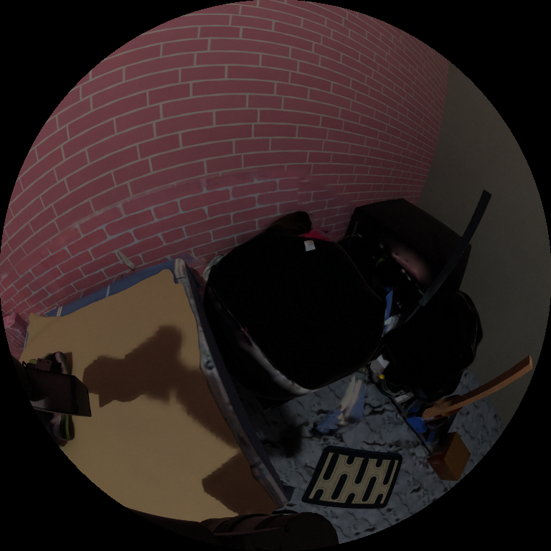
The patterned floor rug seen at [336, 480] is how far from the camera? 0.52 meters.
The spot at [85, 372] is how far from the camera? 0.22 meters.
The spot at [199, 382] is how far from the camera? 0.27 meters.
The spot at [351, 471] is how far from the camera? 0.55 meters.
The spot at [400, 378] is how far from the camera? 0.64 meters.
The spot at [285, 269] is how far from the camera? 0.57 meters.
i need the depth for the spot at [184, 418] 0.22 meters.
Find the depth of the spot at [290, 271]. 0.57 meters.
